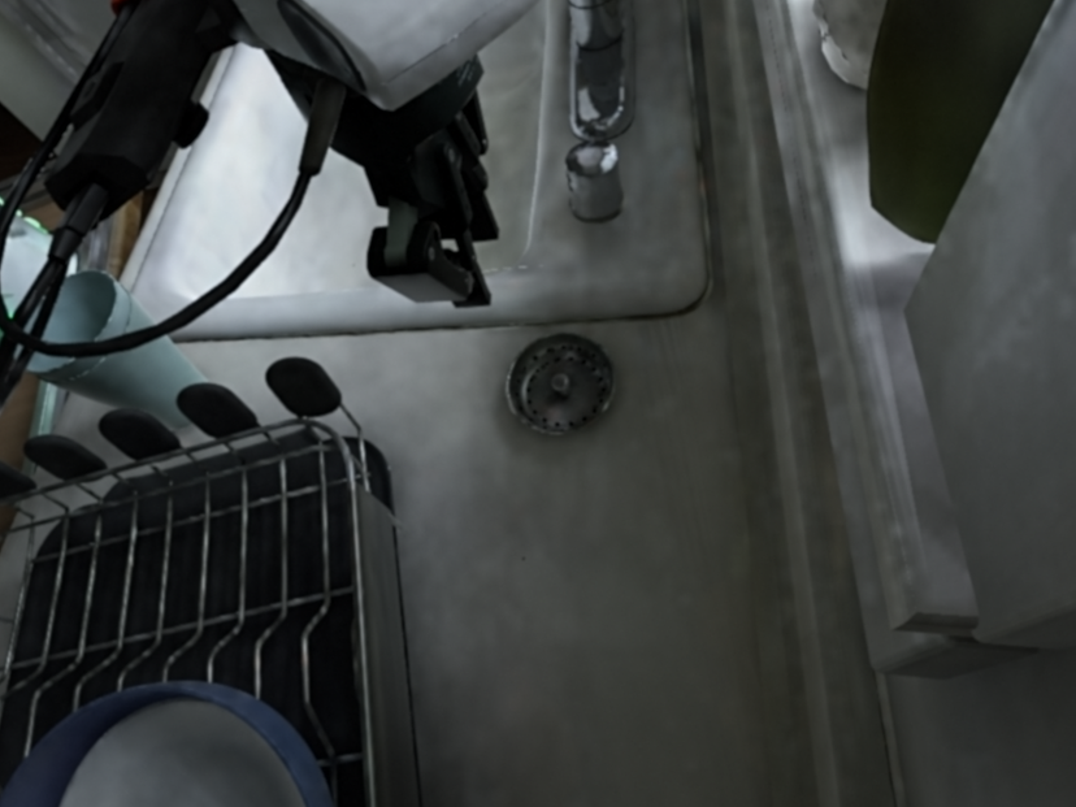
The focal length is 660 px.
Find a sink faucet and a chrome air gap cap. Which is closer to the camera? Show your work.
Sink faucet: pixel (608, 12), depth ≈ 61.1 cm
Chrome air gap cap: pixel (608, 196), depth ≈ 53.4 cm
Depths: 53.4 < 61.1
Closer: chrome air gap cap
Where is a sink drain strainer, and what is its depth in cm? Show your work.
Location: (569, 389)
Opposite edges: (505, 383), (615, 383)
Span in the image = 615 − 505 = 110 px
Real span ≈ 7.8 cm
Distance = focal length × real span ÷ span in the image = 660 × 7.8 ÷ 110 = 46.8 cm
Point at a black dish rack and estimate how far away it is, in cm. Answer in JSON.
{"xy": [143, 576], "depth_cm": 49.7}
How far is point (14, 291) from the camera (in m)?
0.753
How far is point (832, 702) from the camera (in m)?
0.297
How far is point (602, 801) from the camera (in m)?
0.364
